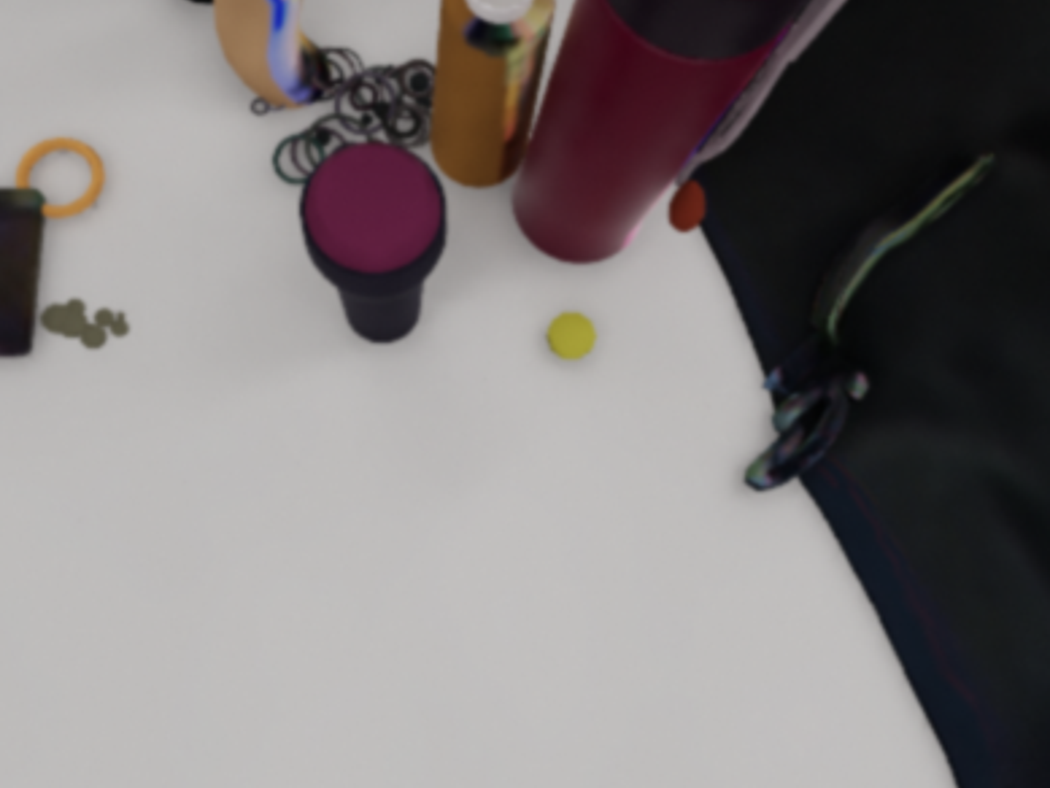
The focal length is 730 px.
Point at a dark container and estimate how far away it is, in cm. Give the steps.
Location: (384, 214)
Endpoints: (305, 241), (444, 241)
Apparent size = 444 - 305 = 139 px
Actual size ≈ 4.9 cm
Distance = focal length × actual size / apparent size = 730 × 4.9 / 139 = 25.7 cm
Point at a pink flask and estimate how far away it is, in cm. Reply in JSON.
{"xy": [678, 66], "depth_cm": 22.4}
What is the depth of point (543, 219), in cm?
35.1
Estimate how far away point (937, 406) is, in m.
0.363
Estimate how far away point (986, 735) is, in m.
0.333
